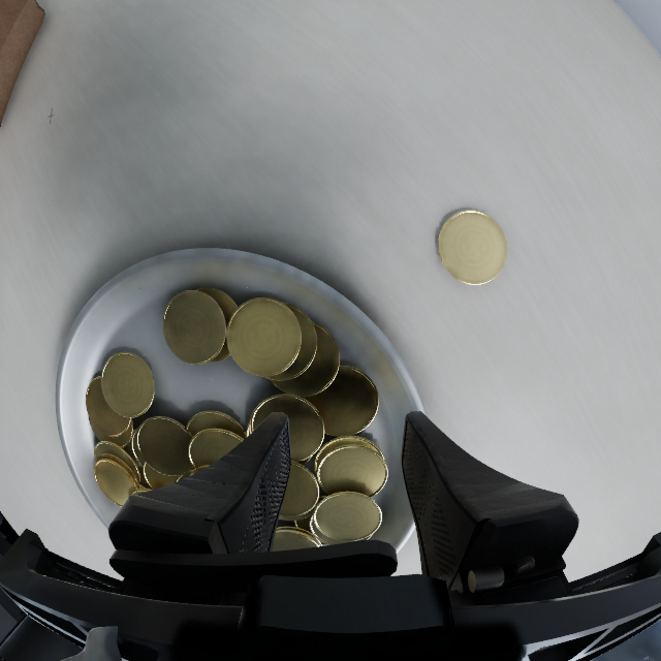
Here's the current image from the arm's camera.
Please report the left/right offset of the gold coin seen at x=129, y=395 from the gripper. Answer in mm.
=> It comes to 109 millimetres left.
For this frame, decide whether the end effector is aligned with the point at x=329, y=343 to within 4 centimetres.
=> Yes
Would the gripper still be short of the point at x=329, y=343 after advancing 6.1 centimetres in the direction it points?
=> No
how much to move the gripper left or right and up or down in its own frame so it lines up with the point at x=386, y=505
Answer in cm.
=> It's 2.2 centimetres right and 5.9 centimetres down.
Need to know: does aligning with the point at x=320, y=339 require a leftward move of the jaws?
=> Yes
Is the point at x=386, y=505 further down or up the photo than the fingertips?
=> The point at x=386, y=505 is further down in the photo.
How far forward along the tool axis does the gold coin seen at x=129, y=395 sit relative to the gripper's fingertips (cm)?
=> Approx. 2.6 centimetres.
